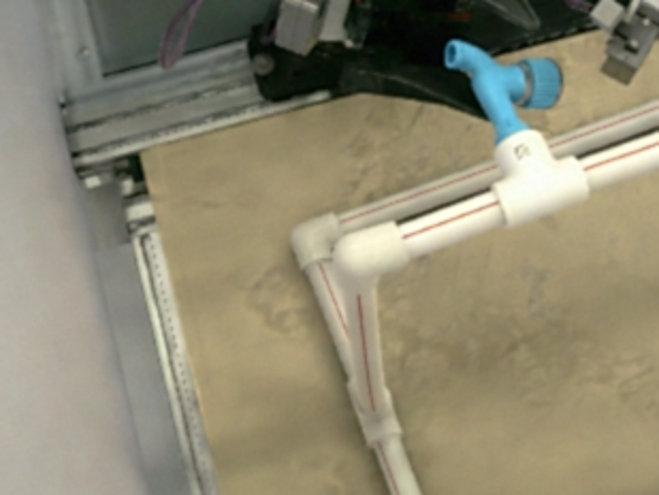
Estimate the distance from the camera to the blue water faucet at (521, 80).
Approximately 1.00 m.
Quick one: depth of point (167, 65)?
The camera is 1.05 m from point (167, 65).
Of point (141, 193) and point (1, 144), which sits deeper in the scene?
Probably point (141, 193).
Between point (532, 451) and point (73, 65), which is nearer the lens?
Point (532, 451) is in front.
